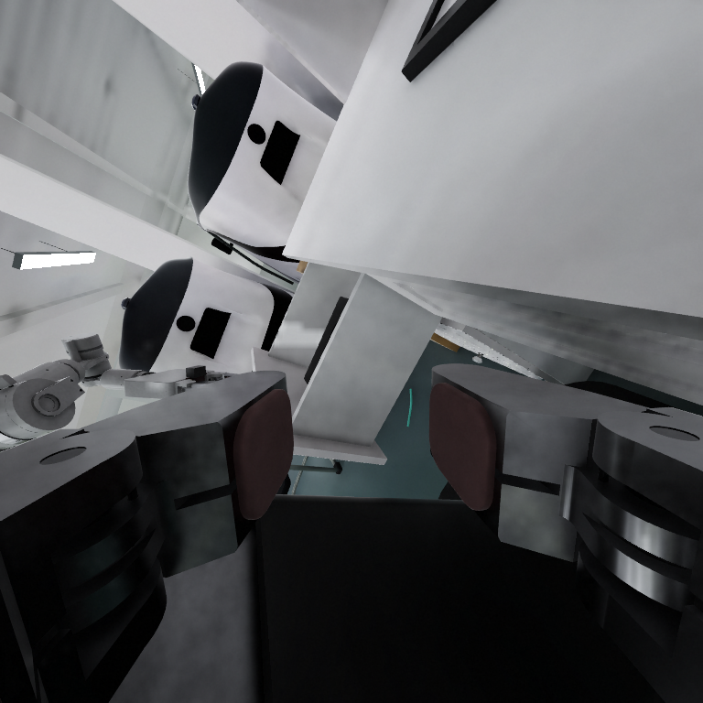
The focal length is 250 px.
Tell me how far into the scene point (149, 653) sits, measured from the camera. Answer in cm. Tell me briefly.
Answer: Approximately 7.9 centimeters.
Can you tell how far point (658, 686) is from the camera, in cm? Tell me briefly.
Answer: Around 3.6 centimeters.
Depth-wise, point (303, 498) or point (263, 382): which comes first? Answer in a sentence.
Answer: I'd say point (263, 382).
